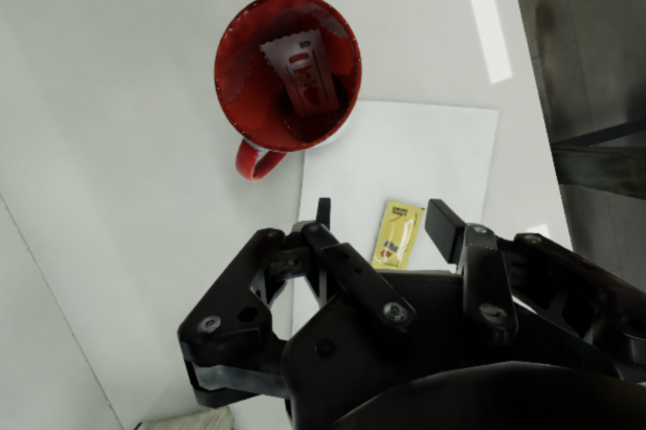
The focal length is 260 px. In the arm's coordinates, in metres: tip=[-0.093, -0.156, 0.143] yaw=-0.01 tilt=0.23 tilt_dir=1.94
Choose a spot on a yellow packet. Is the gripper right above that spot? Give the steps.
Yellow packet: at (399, 224)
Where the gripper would land: (367, 186)
Offset right in the image ≈ 0.032 m
Offset up in the image ≈ -0.037 m
Image right, in the arm's axes = (cos(yaw), sin(yaw)) = (cos(-0.01), sin(-0.01)) = (1.000, -0.010)
Image up, in the arm's axes = (-sin(yaw), cos(yaw)) = (0.010, 1.000)
Move = offset right × image right + offset up × image up = 0.032 × (1.000, -0.010) + (-0.037) × (0.010, 1.000) = (0.032, -0.037) m
Target = tip + move = (-0.093, -0.156) + (0.032, -0.037) = (-0.061, -0.193) m
Length of the move = √(0.032² + (-0.037)²) = 0.049 m
Lined up (within 0.02 m)? 0.049 ≥ 0.02, so no
